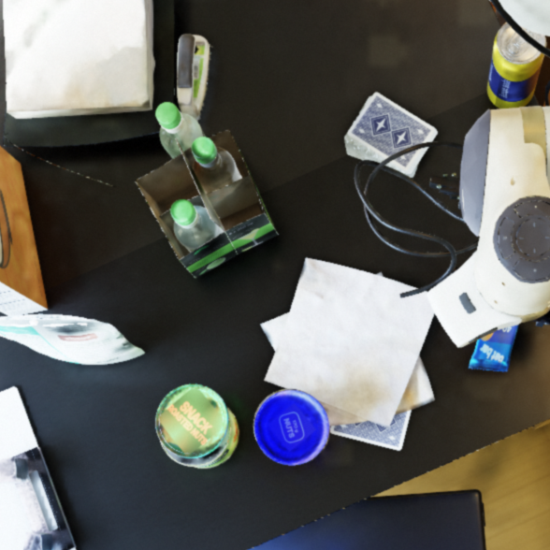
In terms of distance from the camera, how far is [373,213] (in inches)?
43.42

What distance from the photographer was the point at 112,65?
4.458 ft

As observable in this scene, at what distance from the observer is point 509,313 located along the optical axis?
1041 mm

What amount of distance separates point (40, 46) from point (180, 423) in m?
0.478

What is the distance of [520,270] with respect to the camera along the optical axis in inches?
36.51

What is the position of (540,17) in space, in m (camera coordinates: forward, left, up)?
(0.820, -0.191, 0.184)

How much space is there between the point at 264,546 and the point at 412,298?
0.470 metres

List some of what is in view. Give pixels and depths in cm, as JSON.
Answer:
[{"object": "snack pouch", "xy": [53, 331], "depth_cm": 123.0}, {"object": "loose napkins", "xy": [372, 354], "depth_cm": 132.3}]

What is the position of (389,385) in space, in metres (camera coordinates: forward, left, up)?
(1.313, -0.136, -0.131)

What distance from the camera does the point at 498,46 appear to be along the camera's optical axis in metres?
1.237

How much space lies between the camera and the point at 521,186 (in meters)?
0.942

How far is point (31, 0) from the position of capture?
1.384 metres

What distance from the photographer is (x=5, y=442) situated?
1.365 meters
